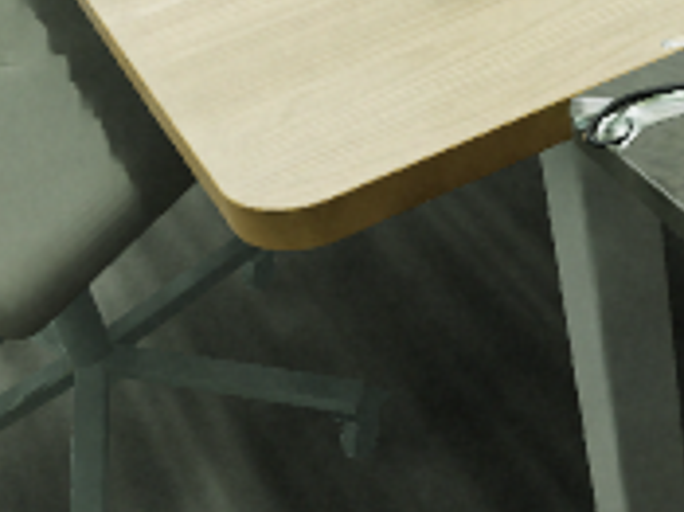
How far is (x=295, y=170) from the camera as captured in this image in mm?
768

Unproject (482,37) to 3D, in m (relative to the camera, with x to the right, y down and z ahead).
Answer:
(0.084, -0.131, 0.838)

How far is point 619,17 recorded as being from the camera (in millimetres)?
823

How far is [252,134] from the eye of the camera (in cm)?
80.5

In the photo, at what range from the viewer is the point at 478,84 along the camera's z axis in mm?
797

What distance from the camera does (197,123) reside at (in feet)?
2.72

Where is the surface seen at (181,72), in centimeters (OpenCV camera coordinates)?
(-9.8, -11.3, 88.0)

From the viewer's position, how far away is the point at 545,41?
32.25 inches

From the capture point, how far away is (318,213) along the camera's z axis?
74.3 centimetres

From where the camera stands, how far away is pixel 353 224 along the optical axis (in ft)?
2.48

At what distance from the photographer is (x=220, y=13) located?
3.057ft
